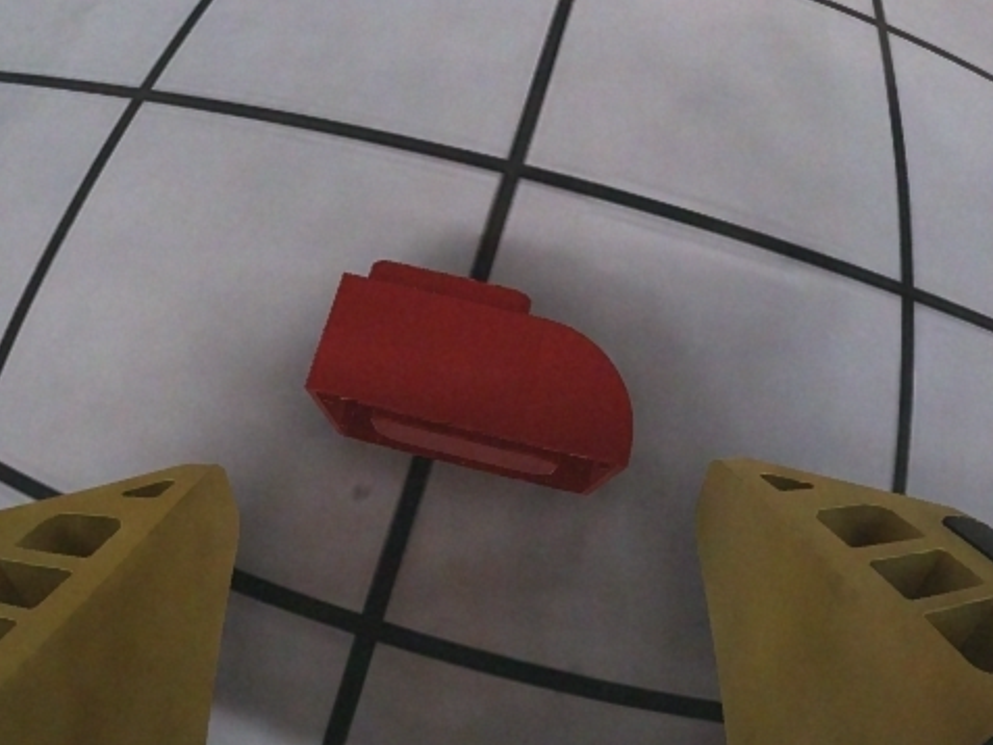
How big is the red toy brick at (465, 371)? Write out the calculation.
Physical size ≈ 4.7 cm
Edges: (320, 335), (632, 413)
Size in pixels = √((632 − 320)² + (413 − 335)²) = 322 px
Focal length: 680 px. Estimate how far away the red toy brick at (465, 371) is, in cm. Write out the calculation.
Depth = focal length × physical size / size in pixels = 680 × 4.7 / 322 = 9.9 cm
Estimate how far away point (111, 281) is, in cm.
13.7
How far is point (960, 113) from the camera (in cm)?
15.9
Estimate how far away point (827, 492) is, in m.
0.075
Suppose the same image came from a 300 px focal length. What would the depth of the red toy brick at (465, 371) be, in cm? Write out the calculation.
Depth = focal length × physical size / size in pixels = 300 × 4.7 / 322 = 4.4 cm
